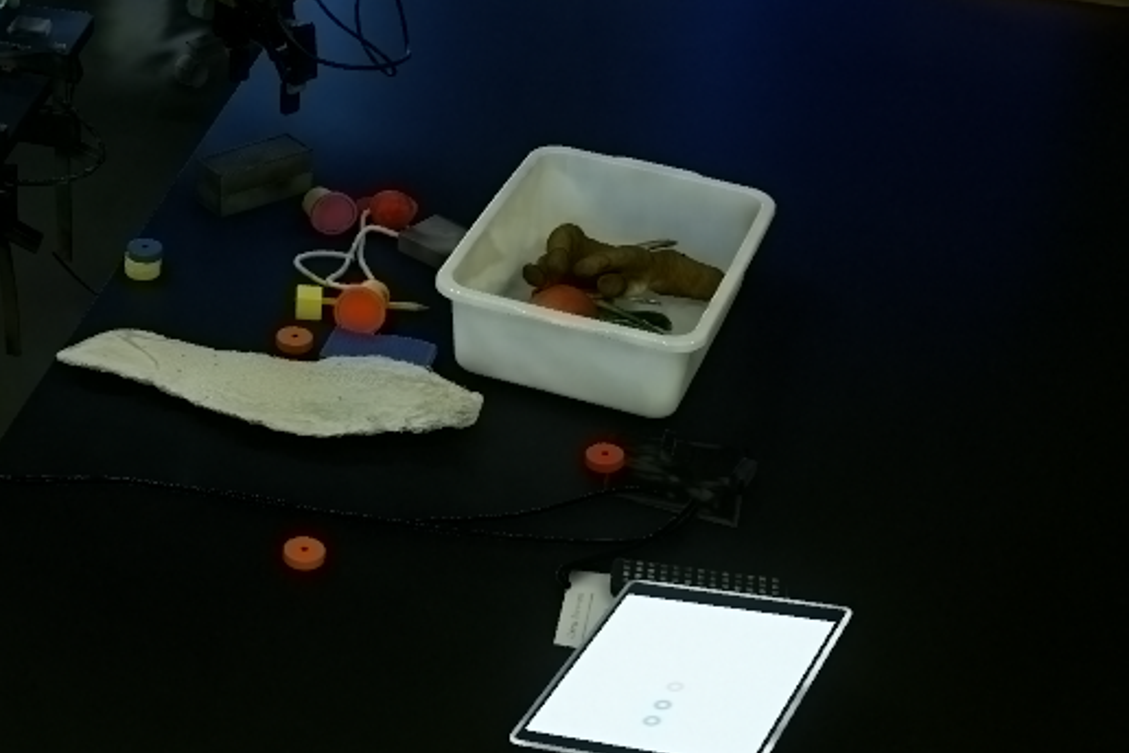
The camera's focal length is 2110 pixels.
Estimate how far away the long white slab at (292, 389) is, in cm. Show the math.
True size ≈ 37.1 cm
Opposite edges: (89, 368), (478, 409)
Size in pixels = √((478 - 89)² + (409 - 368)²) = 391 px
Depth = focal length × true size / size in pixels = 2110 × 37.1 / 391 = 200.2 cm
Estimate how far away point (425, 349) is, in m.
2.10
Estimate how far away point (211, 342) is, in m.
2.11
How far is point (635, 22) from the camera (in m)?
2.83
